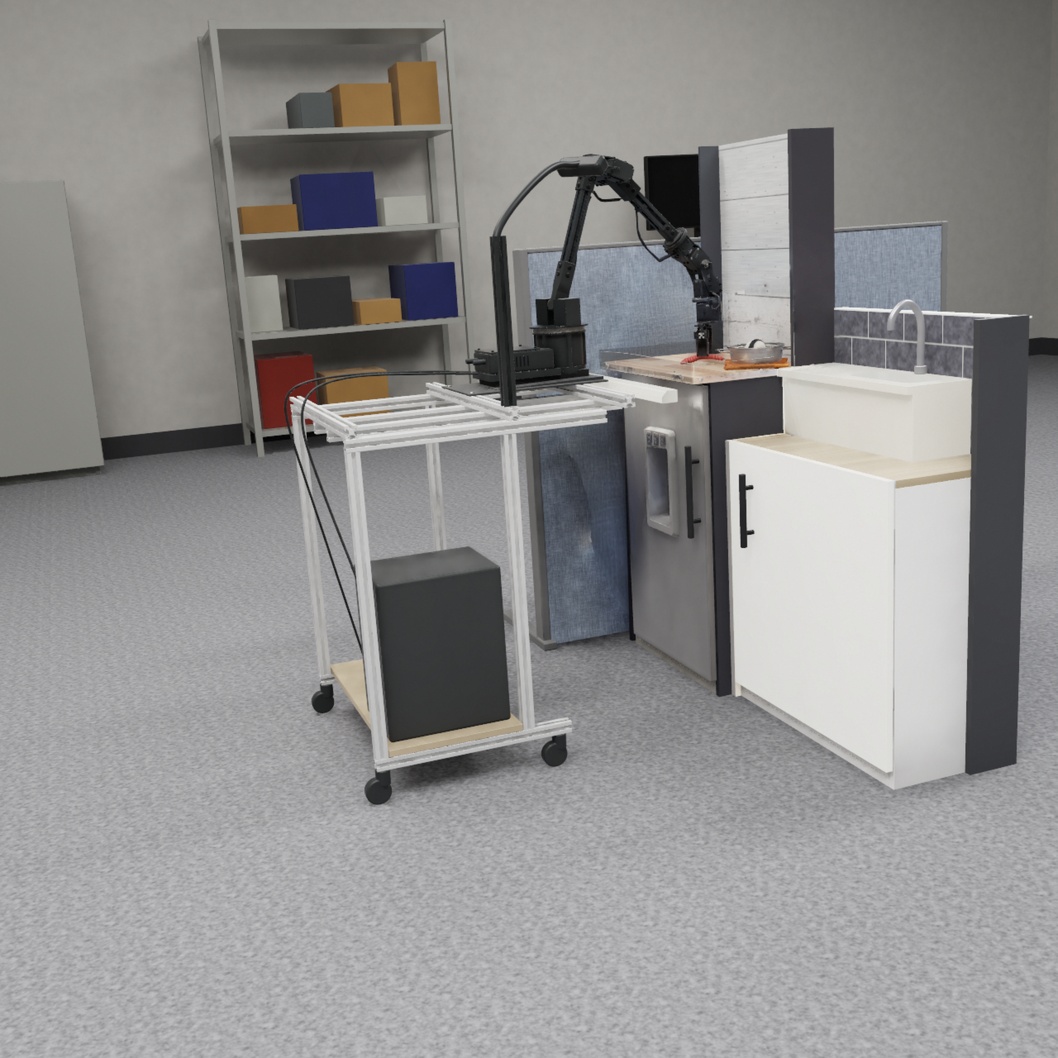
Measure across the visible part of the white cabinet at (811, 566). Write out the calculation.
True size ≈ 45.5 cm
Edges: (811, 459), (811, 728)
Size in the image = 728 - 459 = 269 px
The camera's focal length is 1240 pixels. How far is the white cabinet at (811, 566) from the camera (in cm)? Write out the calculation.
Depth = focal length * true size / size in the image = 1240 * 45.5 / 269 = 209.7 cm
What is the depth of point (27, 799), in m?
2.053
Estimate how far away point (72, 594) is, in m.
3.328
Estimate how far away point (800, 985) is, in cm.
142.0
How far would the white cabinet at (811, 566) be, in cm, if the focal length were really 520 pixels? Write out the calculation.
Depth = focal length * true size / size in the image = 520 * 45.5 / 269 = 88.0 cm
